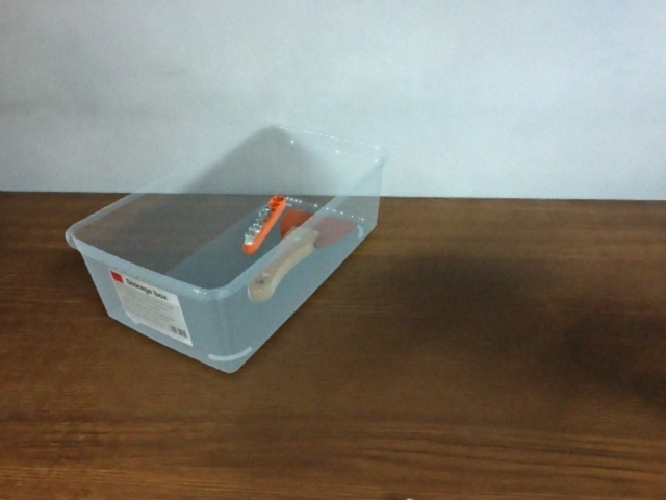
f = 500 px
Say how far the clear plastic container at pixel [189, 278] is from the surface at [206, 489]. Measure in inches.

9.7

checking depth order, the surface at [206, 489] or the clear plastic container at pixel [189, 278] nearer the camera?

surface at [206, 489]

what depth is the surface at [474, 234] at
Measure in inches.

24.4

